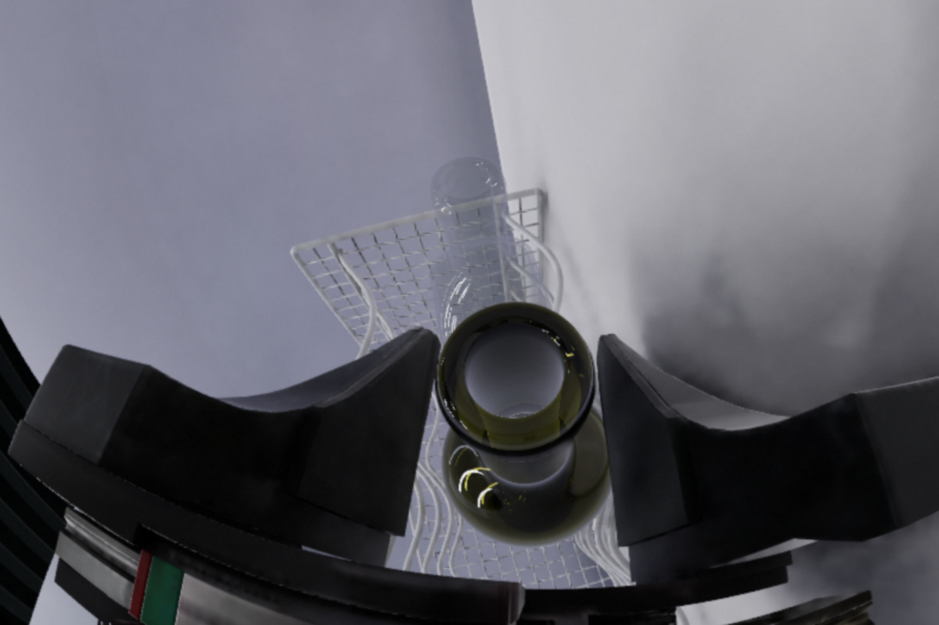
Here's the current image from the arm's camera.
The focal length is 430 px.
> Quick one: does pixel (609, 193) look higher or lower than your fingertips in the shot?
higher
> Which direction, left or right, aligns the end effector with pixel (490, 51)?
left
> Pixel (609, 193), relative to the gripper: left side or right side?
right
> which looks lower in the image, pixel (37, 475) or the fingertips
pixel (37, 475)
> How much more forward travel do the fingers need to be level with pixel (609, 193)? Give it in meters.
0.039 meters
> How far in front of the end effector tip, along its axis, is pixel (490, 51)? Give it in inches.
10.0 inches
